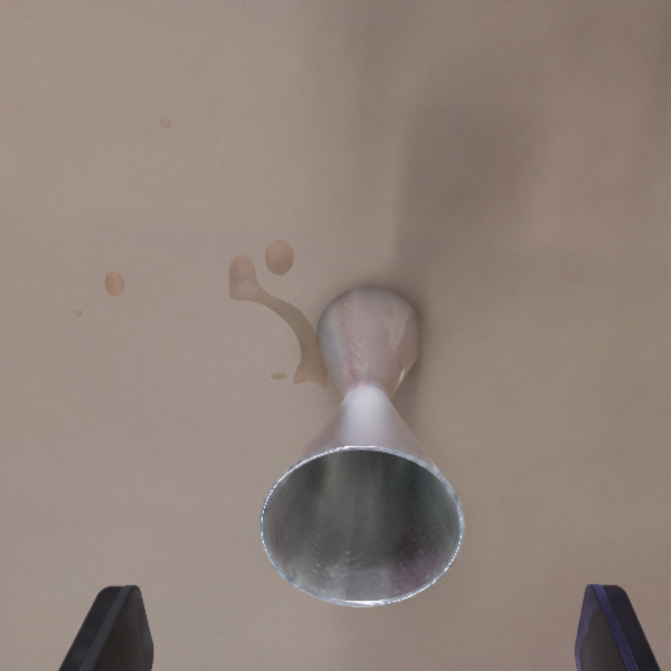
Looking at the point at (659, 467) and the silver metal jigger at (366, 510), the camera sits closer to the silver metal jigger at (366, 510).
Looking at the point at (107, 581) and the point at (481, 131), the camera sits closer to the point at (481, 131).
Looking at the point at (155, 545) and the point at (118, 233), the camera sits closer to the point at (118, 233).
The camera is separated from the point at (217, 203) by 234 millimeters.
The distance from the camera to the point at (186, 121) is 224 millimeters.
The direct distance between the silver metal jigger at (366, 510) and the point at (118, 233) works out to 140 millimeters.
